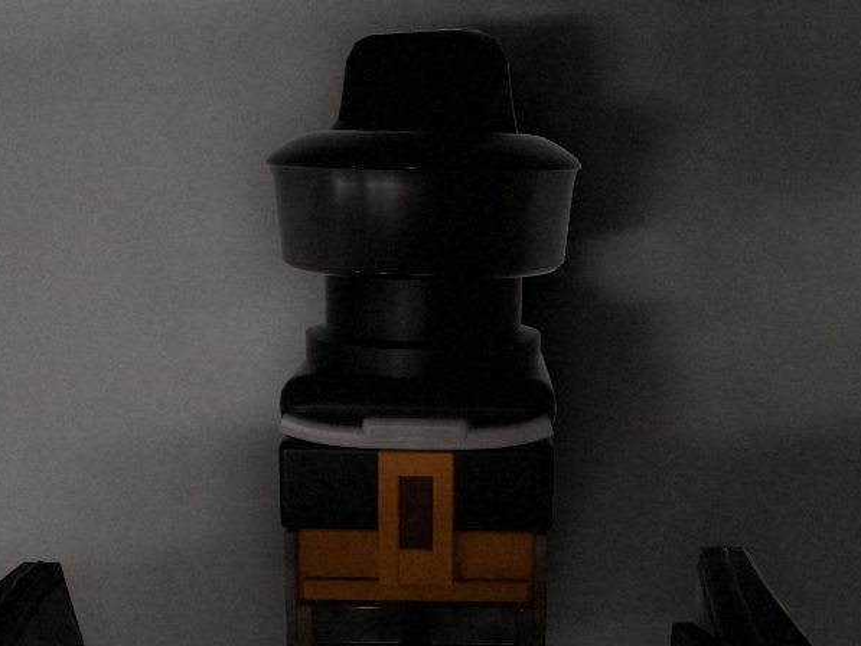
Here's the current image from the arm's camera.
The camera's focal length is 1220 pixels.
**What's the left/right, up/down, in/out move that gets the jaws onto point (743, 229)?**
41 mm right, then 25 mm up, then 42 mm forward.

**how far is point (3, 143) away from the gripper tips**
About 75 mm.

